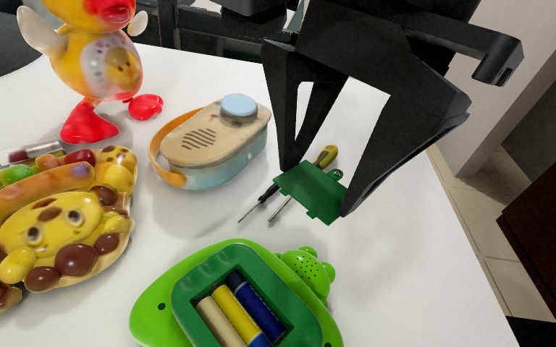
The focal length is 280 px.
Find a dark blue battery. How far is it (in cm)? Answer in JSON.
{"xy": [252, 305], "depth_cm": 15.2}
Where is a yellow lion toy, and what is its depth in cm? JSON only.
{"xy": [41, 238], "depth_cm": 19.5}
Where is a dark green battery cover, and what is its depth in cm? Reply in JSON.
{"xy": [323, 193], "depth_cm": 17.3}
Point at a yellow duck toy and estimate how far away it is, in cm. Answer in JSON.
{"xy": [103, 50], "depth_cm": 27.3}
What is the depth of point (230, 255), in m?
0.171
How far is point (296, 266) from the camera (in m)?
0.194
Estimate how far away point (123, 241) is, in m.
0.217
